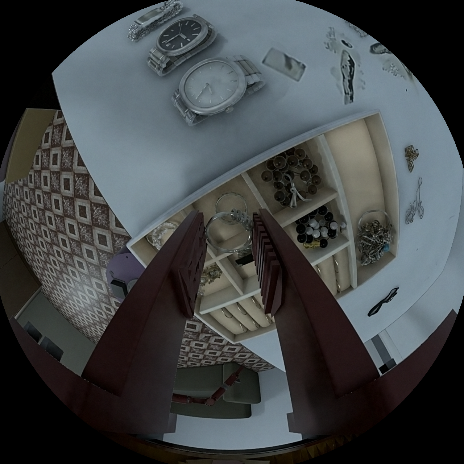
In the end effector's frame, what displacement reaches the dark beaded bracelets at x=313, y=169 in millimeters?
right: 55, up: 31 and forward: 28
The beaded jewelry at x=328, y=231 is on the left or the right of the end effector?
right
Is the fingertip distance to the silver watch at x=159, y=58 shorter than 80 mm? True or false?
false
Camera frame question: should the TCP go up or down to point at the beaded jewelry at x=328, y=231?
down
